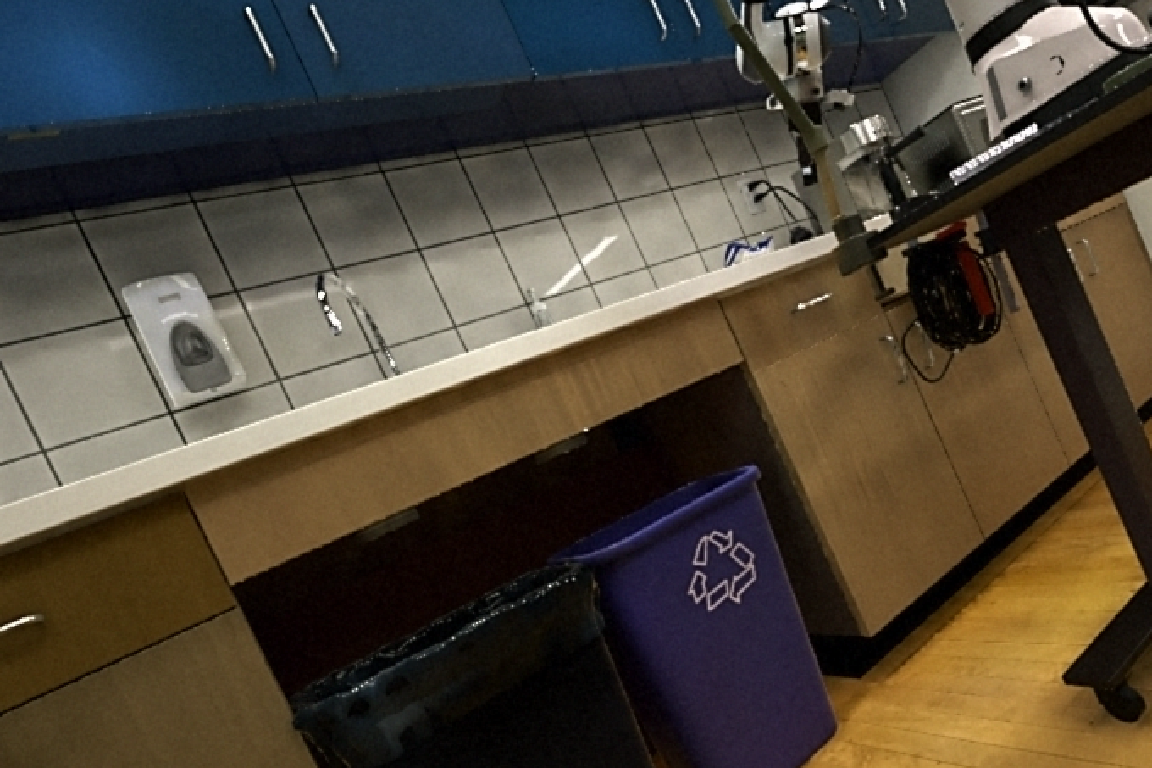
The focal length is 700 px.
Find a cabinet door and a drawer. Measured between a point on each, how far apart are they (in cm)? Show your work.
Cabinet door: at (873, 528), depth ≈ 142.1 cm
Drawer: at (134, 567), depth ≈ 81.3 cm
Gap across the image ≈ 104.7 cm
Depth gap = 142.1 - 81.3 = 60.8 cm
Total distance = sqrt(gap across the image^2 + depth gap^2) = sqrt(104.7^2 + 60.8^2) = 121.1 cm
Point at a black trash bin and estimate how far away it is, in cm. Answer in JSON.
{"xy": [526, 687], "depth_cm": 97.0}
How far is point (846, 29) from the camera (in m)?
2.065
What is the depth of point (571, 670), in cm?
100.8
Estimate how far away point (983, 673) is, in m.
1.250
